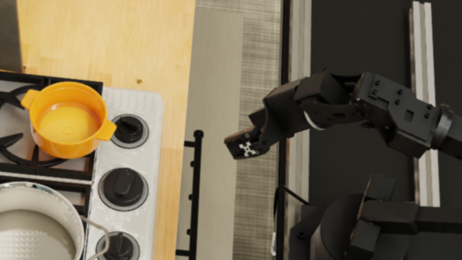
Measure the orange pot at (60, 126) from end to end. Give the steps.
Actual span ≈ 9.4 cm
Endpoints: (31, 131), (105, 104)
Span in pixels = √((105 - 31)² + (131 - 104)²) = 79 px
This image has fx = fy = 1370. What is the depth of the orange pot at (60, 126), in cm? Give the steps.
Distance = focal length · actual span / span in pixels = 1370 · 9.4 / 79 = 163.0 cm
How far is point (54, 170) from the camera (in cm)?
162.6
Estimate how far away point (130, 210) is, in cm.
162.2
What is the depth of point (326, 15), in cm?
185.9
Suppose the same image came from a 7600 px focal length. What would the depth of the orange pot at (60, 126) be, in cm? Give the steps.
Distance = focal length · actual span / span in pixels = 7600 · 9.4 / 79 = 904.3 cm
